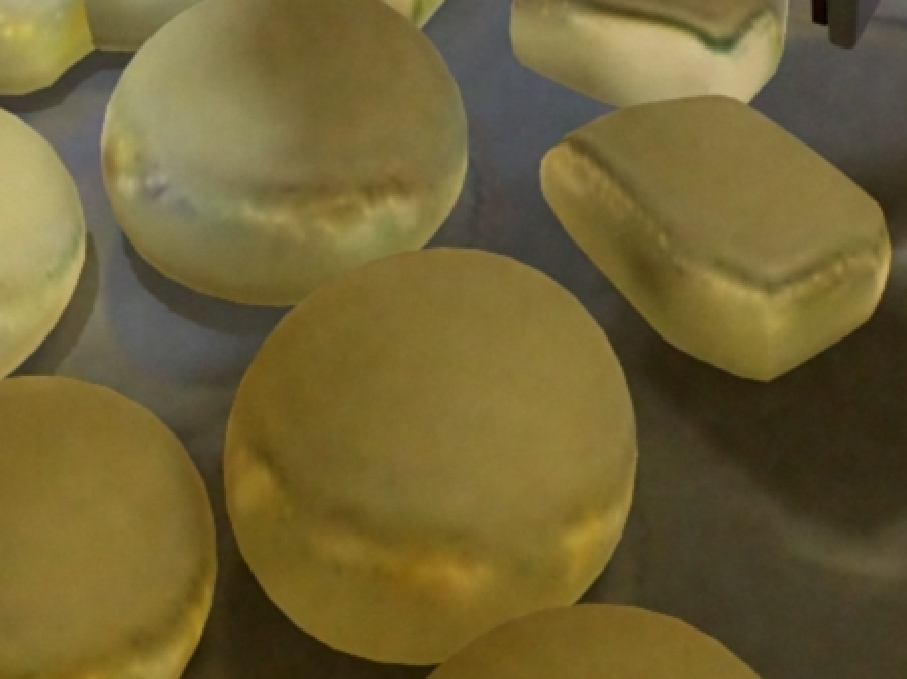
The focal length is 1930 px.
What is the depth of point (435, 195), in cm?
26.3
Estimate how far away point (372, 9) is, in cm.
27.2
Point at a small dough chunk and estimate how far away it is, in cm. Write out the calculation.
Pixel: (708, 1)
Edge pixels: (511, 10), (787, 10)
Apparent size = 787 - 511 = 276 px
Actual size ≈ 4.1 cm
Distance from the camera = focal length · actual size / apparent size = 1930 · 4.1 / 276 = 28.7 cm
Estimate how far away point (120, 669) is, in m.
0.210
